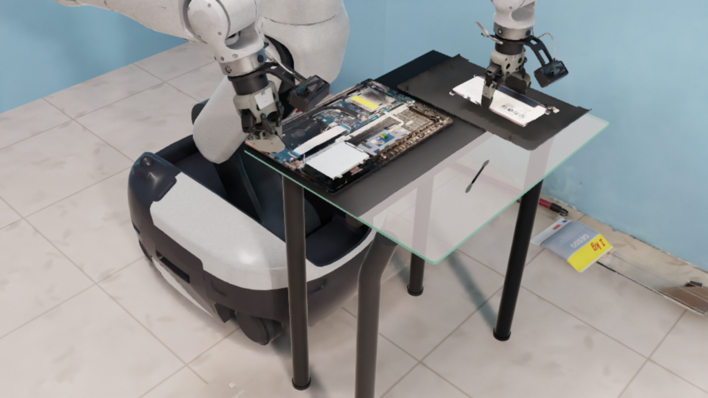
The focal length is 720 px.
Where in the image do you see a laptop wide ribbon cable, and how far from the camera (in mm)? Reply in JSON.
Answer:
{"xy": [334, 130], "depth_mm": 1476}

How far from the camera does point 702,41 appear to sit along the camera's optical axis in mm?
1985

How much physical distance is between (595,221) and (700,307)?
0.452 meters

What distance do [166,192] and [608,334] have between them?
1.318 m

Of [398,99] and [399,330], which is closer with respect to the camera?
[398,99]

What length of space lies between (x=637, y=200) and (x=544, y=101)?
2.994 ft

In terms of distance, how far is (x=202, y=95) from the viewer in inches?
123.02

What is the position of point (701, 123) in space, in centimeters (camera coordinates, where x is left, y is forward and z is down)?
(-100.7, 209.0, -22.0)

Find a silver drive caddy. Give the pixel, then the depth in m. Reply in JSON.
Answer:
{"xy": [331, 159], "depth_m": 1.397}

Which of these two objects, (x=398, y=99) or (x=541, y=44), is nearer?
(x=541, y=44)

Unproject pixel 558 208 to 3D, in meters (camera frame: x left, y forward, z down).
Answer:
(-0.710, 2.504, 0.032)

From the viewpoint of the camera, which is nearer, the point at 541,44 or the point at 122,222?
the point at 541,44

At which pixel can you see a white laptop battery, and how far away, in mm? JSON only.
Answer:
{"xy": [520, 109], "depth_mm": 1503}

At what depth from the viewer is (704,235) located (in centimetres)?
224.6

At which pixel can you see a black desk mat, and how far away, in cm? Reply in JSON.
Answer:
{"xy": [419, 158], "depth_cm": 143.4}

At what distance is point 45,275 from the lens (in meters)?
2.227

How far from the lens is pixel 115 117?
2968mm

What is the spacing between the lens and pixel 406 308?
2.143m

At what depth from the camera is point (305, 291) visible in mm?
1703

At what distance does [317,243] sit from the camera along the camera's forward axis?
2.022 m

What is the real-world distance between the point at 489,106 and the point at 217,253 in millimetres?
787
